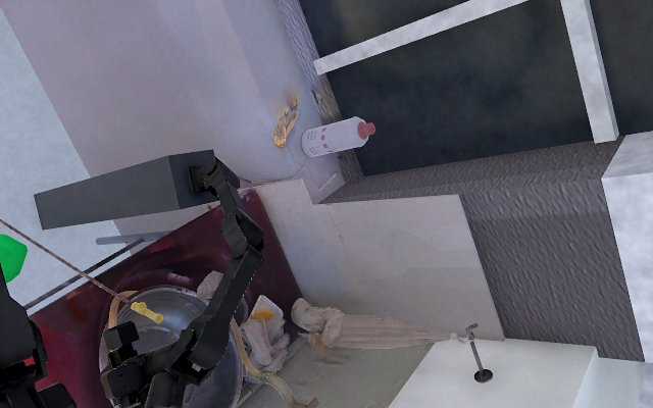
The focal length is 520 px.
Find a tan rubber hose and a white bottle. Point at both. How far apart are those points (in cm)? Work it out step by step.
Tan rubber hose: pixel (240, 343), depth ~ 127.6 cm
White bottle: pixel (343, 136), depth ~ 134.6 cm
Gap in the image plane ~ 57.3 cm
Depth gap = 134.6 - 127.6 = 7.0 cm
Straight-line distance = sqrt(gap in the image plane**2 + depth gap**2) = sqrt(57.3**2 + 7.0**2) = 57.7 cm
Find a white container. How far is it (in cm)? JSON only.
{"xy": [266, 303], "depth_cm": 149.2}
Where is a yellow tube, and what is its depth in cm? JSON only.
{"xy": [146, 311], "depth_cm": 108.3}
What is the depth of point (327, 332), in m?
1.307
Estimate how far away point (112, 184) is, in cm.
155.2
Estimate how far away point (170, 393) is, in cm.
86.7
